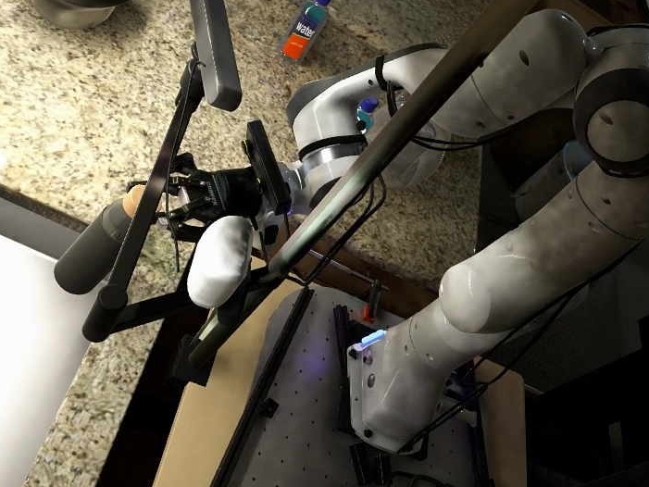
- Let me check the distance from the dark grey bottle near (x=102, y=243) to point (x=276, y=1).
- A straight line from the dark grey bottle near (x=102, y=243) to point (x=276, y=1) would be 31.0 inches long.
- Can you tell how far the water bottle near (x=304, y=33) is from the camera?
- The water bottle near (x=304, y=33) lies at roughly 54.9 inches from the camera.
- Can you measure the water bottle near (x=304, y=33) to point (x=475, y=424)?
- As the crow flies, the water bottle near (x=304, y=33) to point (x=475, y=424) is 33.6 inches.
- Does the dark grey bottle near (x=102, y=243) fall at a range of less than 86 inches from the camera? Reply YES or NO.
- YES
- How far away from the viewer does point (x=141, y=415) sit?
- The camera sees point (x=141, y=415) at a depth of 68.6 inches.
